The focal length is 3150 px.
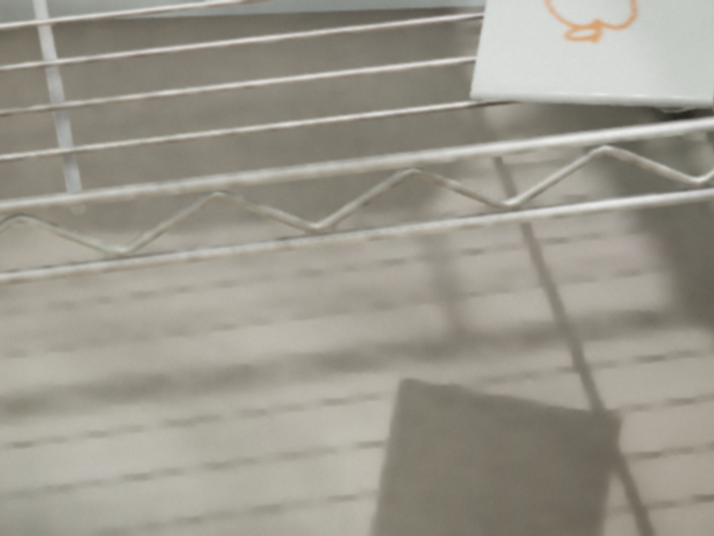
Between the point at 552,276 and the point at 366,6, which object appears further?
the point at 366,6

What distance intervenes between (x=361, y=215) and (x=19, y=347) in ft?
0.596

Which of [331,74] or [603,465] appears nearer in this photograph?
[331,74]

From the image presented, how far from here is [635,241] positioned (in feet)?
4.774

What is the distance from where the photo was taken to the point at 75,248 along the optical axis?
1.472m

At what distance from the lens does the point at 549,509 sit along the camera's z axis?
1.294m

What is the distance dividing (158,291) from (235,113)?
6.21 inches

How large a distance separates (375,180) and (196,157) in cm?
9.1

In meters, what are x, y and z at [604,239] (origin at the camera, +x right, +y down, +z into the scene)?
(0.115, -0.013, 1.458)

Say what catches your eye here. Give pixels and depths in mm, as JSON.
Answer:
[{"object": "wire rack", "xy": [531, 145], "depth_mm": 1063}]

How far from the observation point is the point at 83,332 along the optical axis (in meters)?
1.415

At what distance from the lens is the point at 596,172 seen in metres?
1.506

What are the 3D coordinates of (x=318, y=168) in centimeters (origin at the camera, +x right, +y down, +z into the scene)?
(-1.3, -3.3, 105.4)

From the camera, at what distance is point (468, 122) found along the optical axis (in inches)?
61.00

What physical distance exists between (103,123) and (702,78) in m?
0.540

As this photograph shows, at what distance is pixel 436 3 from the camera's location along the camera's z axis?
5.397 ft

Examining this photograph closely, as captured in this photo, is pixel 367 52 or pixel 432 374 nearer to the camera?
pixel 432 374

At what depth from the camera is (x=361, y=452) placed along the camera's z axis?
4.371 feet
